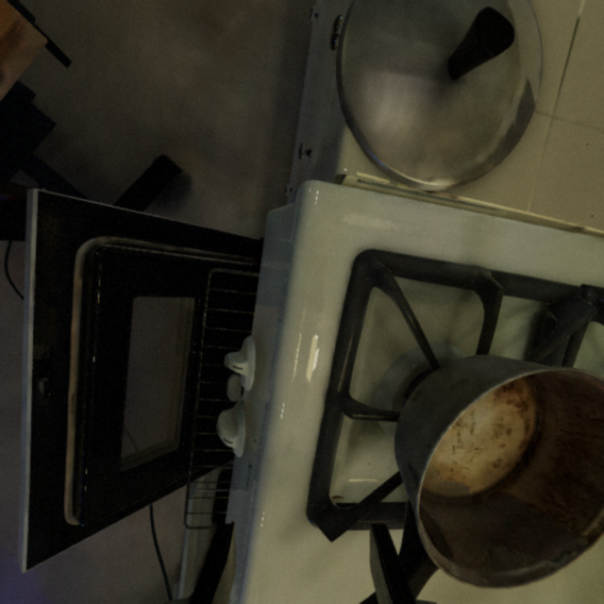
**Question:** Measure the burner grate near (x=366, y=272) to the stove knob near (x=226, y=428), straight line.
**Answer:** 22 cm

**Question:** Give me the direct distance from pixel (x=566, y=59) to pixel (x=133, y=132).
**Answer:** 117 cm

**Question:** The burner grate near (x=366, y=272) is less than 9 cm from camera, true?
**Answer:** No

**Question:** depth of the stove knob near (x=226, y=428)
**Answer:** 29 cm

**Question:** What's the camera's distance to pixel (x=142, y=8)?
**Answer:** 91 cm

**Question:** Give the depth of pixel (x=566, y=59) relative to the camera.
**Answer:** 22 cm

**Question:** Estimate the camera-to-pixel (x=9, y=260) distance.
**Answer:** 98 cm

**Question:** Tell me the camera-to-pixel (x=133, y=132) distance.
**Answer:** 97 cm

